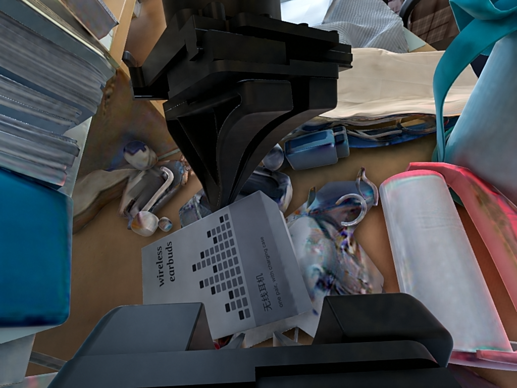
Is the curved silvery ring at pixel 362,213 on the gripper's right or left side?
Answer: It's right for the curved silvery ring at pixel 362,213.
Looking at the image, how far left or right of the fingertips is the spot at pixel 114,213?
Answer: About 17.4 cm to the left, I think.
left/right distance from the fingertips to the spot at pixel 327,56
Answer: Around 3.0 cm to the right.
Lateral shift needed to align the end effector with the spot at pixel 467,173?
Answer: Just about 13.6 cm to the right.
how far do the fingers have to go forward to get to the curved silvery ring at pixel 362,213
Answer: 4.9 cm or so.
Where does the curved silvery ring at pixel 362,213 lie vertically with respect to the gripper's line of approach, according to the wrist camera?
Answer: Looks like 6.1 cm up.
